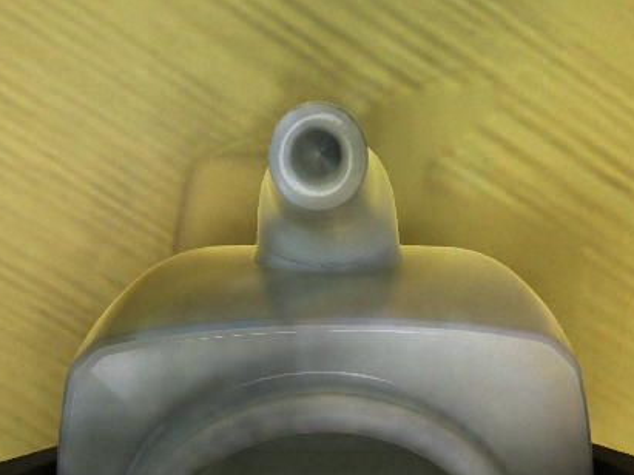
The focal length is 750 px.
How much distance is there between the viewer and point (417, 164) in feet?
0.590

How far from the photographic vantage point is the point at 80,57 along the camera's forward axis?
0.176m

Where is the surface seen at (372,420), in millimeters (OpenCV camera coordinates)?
(6, 19, 77)

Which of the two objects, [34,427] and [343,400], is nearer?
[343,400]

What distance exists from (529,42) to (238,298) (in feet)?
0.377

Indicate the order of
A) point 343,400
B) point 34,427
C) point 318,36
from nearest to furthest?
point 343,400 < point 318,36 < point 34,427

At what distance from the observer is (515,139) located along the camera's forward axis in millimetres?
178

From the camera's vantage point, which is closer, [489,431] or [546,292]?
[489,431]

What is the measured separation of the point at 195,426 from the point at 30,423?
0.135m

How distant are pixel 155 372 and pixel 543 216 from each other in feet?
0.410

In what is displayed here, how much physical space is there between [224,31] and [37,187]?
5.9 centimetres

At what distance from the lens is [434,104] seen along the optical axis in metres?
0.176

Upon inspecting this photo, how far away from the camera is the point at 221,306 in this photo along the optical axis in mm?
86

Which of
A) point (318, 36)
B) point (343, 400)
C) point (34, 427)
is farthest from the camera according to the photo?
point (34, 427)

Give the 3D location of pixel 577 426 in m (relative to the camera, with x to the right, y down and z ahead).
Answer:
(0.029, 0.021, 0.083)

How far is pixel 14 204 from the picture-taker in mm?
185

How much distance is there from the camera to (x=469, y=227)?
18.3cm

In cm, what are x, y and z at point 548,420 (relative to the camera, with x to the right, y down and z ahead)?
(2.6, 2.0, 8.3)

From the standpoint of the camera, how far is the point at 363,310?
83 mm

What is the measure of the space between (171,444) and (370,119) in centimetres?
11.1

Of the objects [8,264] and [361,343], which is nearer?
[361,343]

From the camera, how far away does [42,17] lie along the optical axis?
0.174 meters
